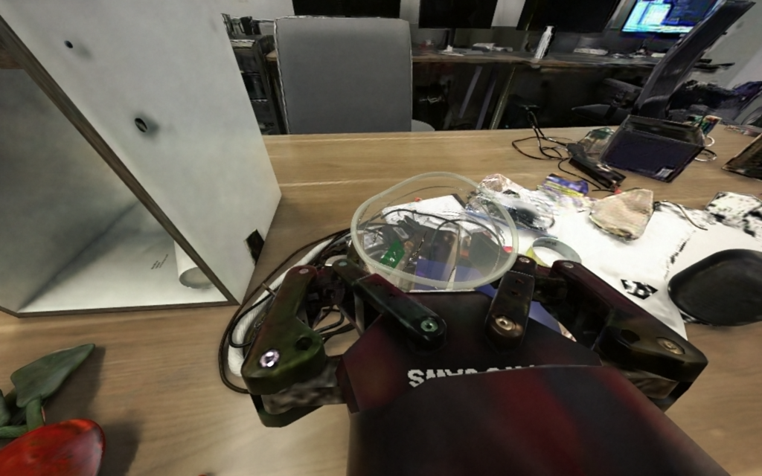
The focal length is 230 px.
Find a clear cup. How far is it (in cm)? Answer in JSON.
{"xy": [449, 227], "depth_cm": 18.9}
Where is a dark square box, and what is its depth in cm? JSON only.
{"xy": [678, 145], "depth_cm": 61.3}
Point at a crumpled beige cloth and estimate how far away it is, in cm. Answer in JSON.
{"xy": [611, 216], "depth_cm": 49.8}
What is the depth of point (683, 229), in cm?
51.7
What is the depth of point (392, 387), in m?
0.06
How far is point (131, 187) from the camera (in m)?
0.20
